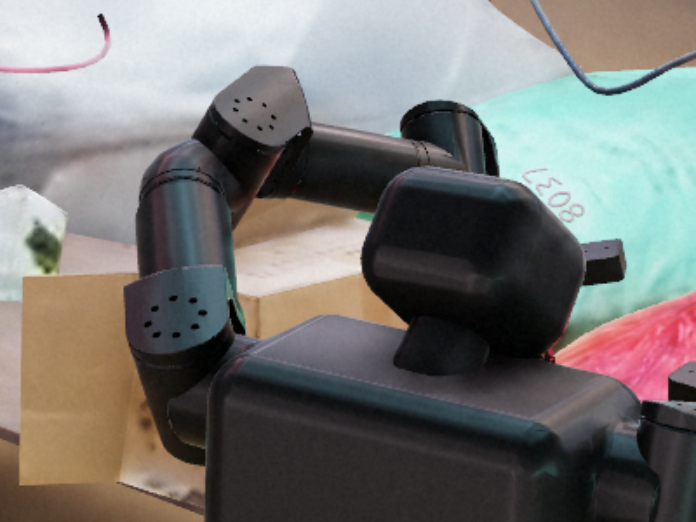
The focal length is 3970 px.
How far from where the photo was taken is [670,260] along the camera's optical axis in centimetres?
436.4

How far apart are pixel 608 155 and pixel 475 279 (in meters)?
1.300

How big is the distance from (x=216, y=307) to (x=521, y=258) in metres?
0.291

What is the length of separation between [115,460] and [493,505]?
3.493 feet

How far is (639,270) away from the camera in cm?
433.5

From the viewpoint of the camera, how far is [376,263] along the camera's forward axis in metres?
3.188

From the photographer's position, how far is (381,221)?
3.199 metres

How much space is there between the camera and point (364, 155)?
365.2 cm

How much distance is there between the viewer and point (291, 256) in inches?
161.43

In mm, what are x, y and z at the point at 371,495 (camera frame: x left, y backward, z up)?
(-19, -3148, -186)

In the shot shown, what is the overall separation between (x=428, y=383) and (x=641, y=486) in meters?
0.195

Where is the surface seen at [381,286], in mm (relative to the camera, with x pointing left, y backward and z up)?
(-27, -3193, -20)

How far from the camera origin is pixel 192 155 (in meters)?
3.521

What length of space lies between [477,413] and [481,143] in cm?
67.0

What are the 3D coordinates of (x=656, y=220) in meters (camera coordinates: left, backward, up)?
(-0.341, -4.371, 0.045)

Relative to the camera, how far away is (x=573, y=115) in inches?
176.86

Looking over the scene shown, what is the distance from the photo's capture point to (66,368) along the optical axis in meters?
4.060

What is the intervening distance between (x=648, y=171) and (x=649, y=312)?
0.293m
